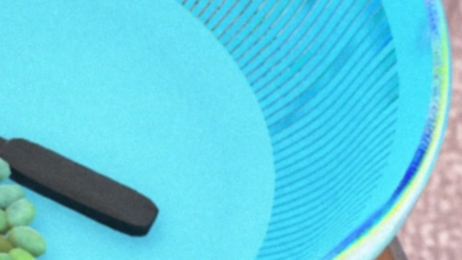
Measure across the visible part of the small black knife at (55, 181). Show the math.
Real size ≈ 1.7 cm
Edges: (47, 198), (67, 157)
Size in pixels = √((67 - 47)² + (198 - 157)²) = 46 px
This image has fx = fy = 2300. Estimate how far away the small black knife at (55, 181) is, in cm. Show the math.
Depth = focal length × real size / size in pixels = 2300 × 1.7 / 46 = 85.0 cm
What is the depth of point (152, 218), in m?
0.81
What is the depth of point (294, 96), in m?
0.84
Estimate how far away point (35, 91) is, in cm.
84.5
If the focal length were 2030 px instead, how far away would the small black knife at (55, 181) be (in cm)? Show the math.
Depth = focal length × real size / size in pixels = 2030 × 1.7 / 46 = 75.0 cm
